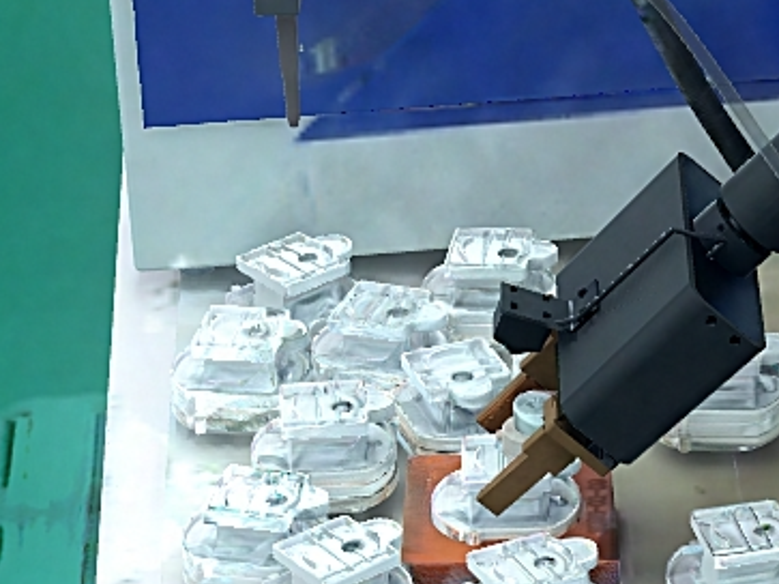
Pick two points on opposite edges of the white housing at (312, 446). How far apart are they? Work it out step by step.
True span ≈ 7.2 cm
Edges: (251, 446), (397, 446)
Span in pixels = 397 − 251 = 146 px
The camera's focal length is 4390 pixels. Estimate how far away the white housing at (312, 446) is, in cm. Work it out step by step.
Depth = focal length × true span ÷ span in pixels = 4390 × 7.2 ÷ 146 = 216.5 cm
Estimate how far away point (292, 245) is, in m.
2.295
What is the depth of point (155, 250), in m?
2.332
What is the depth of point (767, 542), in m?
2.032
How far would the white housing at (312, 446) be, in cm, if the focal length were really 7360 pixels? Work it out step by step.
Depth = focal length × true span ÷ span in pixels = 7360 × 7.2 ÷ 146 = 363.0 cm
